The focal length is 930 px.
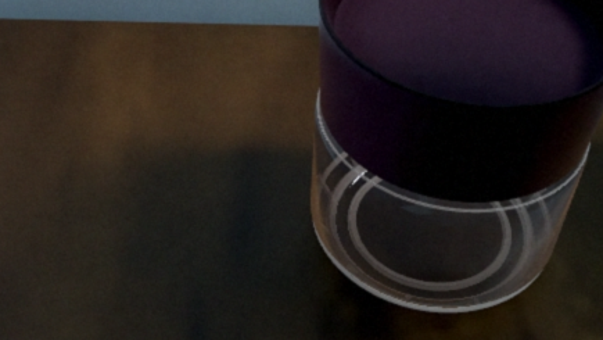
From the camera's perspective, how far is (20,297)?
1.050 ft

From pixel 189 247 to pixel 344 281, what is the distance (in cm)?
5.8

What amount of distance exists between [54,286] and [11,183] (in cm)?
5.5

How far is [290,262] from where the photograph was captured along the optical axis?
0.336 meters

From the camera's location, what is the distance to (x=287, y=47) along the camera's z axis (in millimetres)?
423

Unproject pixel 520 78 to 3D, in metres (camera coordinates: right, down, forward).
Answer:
(0.065, -0.027, 0.273)

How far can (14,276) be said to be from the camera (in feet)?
1.070

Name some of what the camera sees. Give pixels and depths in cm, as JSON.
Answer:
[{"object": "clear jar", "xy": [433, 265], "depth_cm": 29.5}, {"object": "purple lid", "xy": [491, 43], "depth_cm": 28.4}]

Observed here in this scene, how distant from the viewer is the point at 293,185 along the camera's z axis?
0.363 meters

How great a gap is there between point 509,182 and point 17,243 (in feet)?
0.585

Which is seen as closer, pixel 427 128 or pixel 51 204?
pixel 427 128

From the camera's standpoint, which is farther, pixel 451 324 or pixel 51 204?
pixel 51 204

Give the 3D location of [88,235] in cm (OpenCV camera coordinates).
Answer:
(-7.9, 2.4, 34.1)

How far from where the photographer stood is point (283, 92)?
1.316 ft

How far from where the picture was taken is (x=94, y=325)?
313 millimetres

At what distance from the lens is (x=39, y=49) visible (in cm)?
41.5

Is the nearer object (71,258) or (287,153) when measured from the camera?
(71,258)

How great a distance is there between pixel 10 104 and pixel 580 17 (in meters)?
0.233
